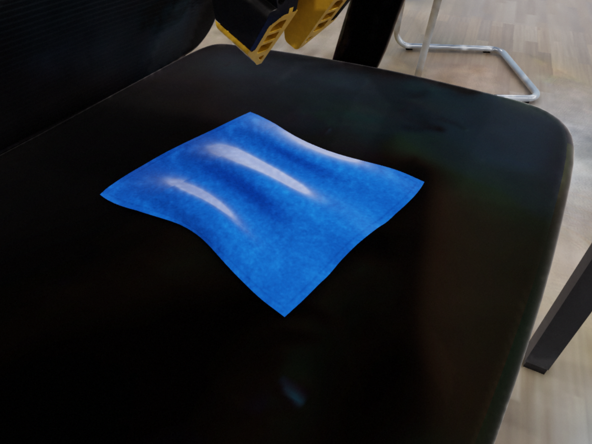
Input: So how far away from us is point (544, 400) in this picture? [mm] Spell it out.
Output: Eight hundred twenty-one millimetres.
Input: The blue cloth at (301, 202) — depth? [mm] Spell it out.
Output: Three hundred forty-one millimetres.
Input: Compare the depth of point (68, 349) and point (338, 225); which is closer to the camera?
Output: Point (68, 349).
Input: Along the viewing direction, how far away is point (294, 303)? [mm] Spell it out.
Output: Two hundred seventy-two millimetres.
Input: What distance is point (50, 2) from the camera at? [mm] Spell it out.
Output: Three hundred ninety-two millimetres.
